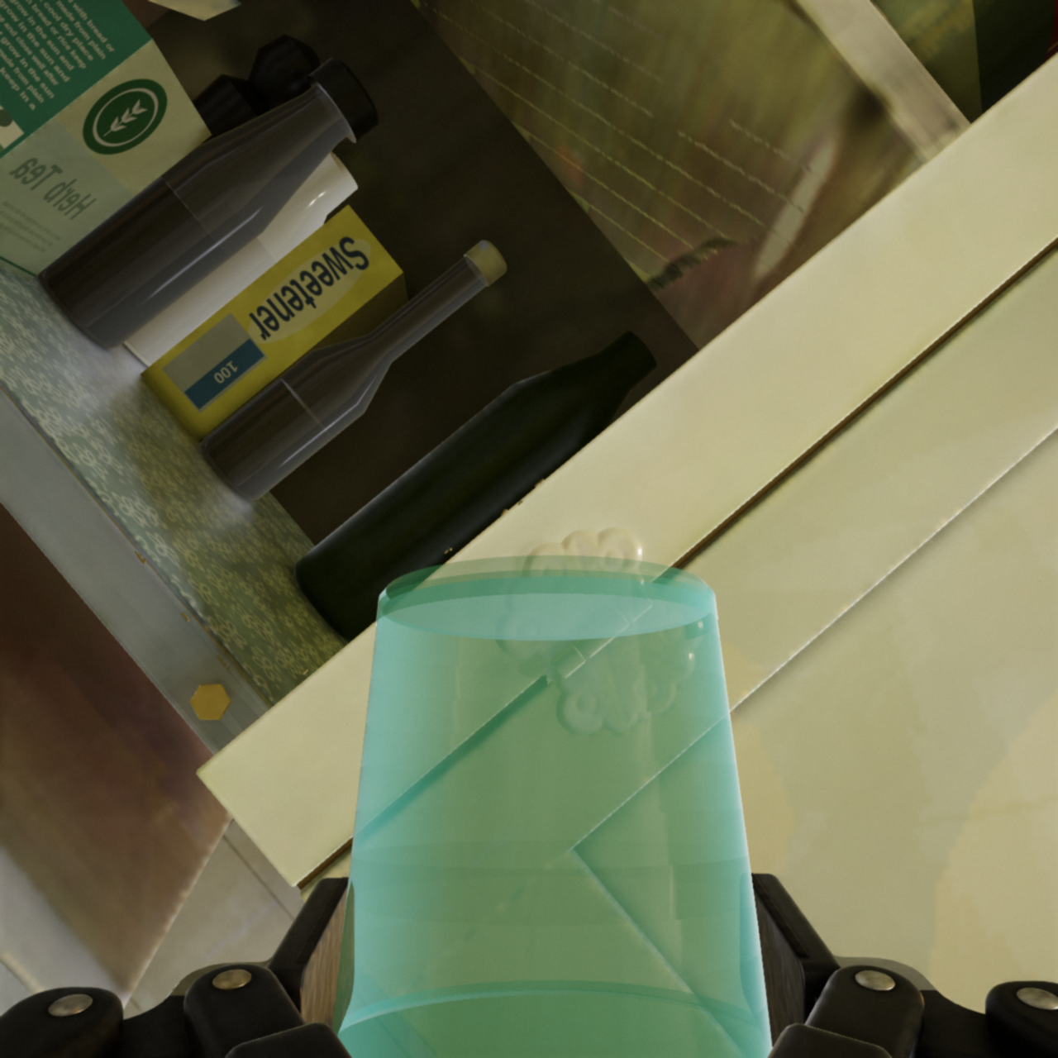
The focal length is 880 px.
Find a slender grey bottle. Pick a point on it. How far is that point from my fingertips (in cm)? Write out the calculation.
Where the fingertips would meet: pixel (545, 913), depth ≈ 16.8 cm
Slender grey bottle: pixel (319, 388), depth ≈ 46.8 cm
Ahead = object depth - fingertip depth = 46.8 - 16.8 = 30.0 cm
Right of the fingertips ≈ -11.5 cm
Down from the fingertips ≈ -14.9 cm
Distance = sqrt(ahead^2 + right^2 + down^2) = sqrt(30.0^2 + (-11.5)^2 + (-14.9)^2) = 35.4 cm
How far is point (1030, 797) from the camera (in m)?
0.27
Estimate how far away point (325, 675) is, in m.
0.25
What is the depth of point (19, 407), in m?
0.27
